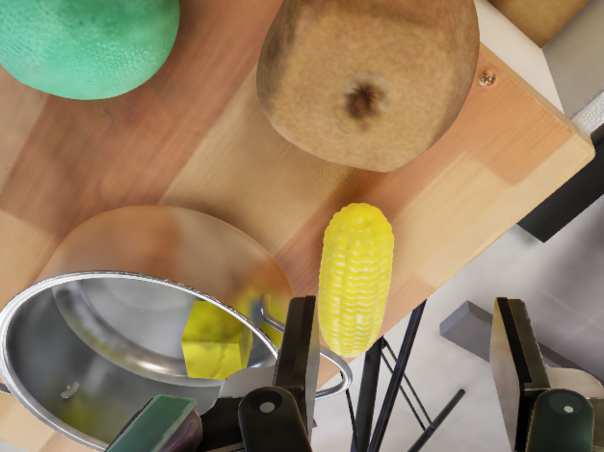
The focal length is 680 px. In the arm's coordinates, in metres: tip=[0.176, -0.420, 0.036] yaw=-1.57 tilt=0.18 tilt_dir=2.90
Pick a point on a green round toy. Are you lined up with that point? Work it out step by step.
Green round toy: at (64, 29)
Where the gripper would land: (408, 160)
Offset right in the image ~ -0.106 m
Offset up in the image ~ 0.053 m
Image right, in the arm's axes = (cos(yaw), sin(yaw)) = (cos(-1.57), sin(-1.57)) = (0.001, -1.000)
Image up, in the arm's axes = (-sin(yaw), cos(yaw)) = (1.000, 0.001)
Move = offset right * image right + offset up * image up = -0.106 * (0.001, -1.000) + 0.053 * (1.000, 0.001) = (0.053, 0.106) m
Goal = tip + move = (0.176, -0.420) + (0.053, 0.106) = (0.229, -0.314) m
Distance to move = sqrt(0.053**2 + 0.106**2) = 0.119 m
Lined up (within 0.02 m)? 0.119 >= 0.02, so no
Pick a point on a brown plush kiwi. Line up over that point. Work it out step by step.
Brown plush kiwi: at (338, 95)
Where the gripper would land: (408, 160)
Offset right in the image ~ -0.023 m
Offset up in the image ~ 0.031 m
Image right, in the arm's axes = (cos(yaw), sin(yaw)) = (cos(-1.57), sin(-1.57)) = (0.001, -1.000)
Image up, in the arm's axes = (-sin(yaw), cos(yaw)) = (1.000, 0.001)
Move = offset right * image right + offset up * image up = -0.023 * (0.001, -1.000) + 0.031 * (1.000, 0.001) = (0.031, 0.023) m
Goal = tip + move = (0.176, -0.420) + (0.031, 0.023) = (0.207, -0.397) m
Distance to move = sqrt(0.031**2 + 0.023**2) = 0.039 m
Lined up to begin with (within 0.02 m)? 0.039 >= 0.02, so no
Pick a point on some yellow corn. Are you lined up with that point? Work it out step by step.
Yellow corn: at (354, 296)
Where the gripper would land: (408, 160)
Offset right in the image ~ -0.022 m
Offset up in the image ~ -0.080 m
Image right, in the arm's axes = (cos(yaw), sin(yaw)) = (cos(-1.57), sin(-1.57)) = (0.001, -1.000)
Image up, in the arm's axes = (-sin(yaw), cos(yaw)) = (1.000, 0.001)
Move = offset right * image right + offset up * image up = -0.022 * (0.001, -1.000) + (-0.080) * (1.000, 0.001) = (-0.080, 0.022) m
Goal = tip + move = (0.176, -0.420) + (-0.080, 0.022) = (0.096, -0.398) m
Distance to move = sqrt((-0.080)**2 + 0.022**2) = 0.083 m
Lined up (within 0.02 m)? 0.083 >= 0.02, so no
